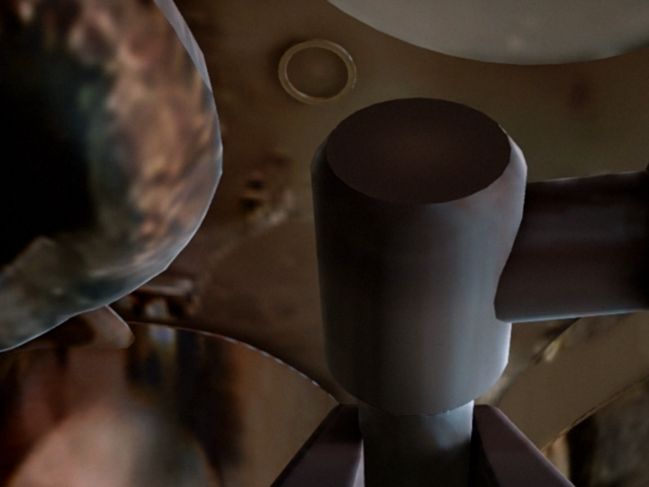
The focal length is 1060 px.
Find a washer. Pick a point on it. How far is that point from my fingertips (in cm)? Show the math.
Where the fingertips would meet: pixel (414, 451), depth ~ 11.2 cm
Washer: pixel (313, 100), depth ~ 35.8 cm
Forward = object depth - fingertip depth = 35.8 - 11.2 = 24.6 cm
Right of the fingertips ~ -2.8 cm
Down from the fingertips ~ -9.4 cm
Distance = sqrt(forward**2 + right**2 + down**2) = sqrt(24.6**2 + (-2.8)**2 + (-9.4)**2) = 26.5 cm
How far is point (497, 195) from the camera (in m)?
0.074
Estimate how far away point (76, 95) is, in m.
0.303
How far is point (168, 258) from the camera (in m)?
0.359
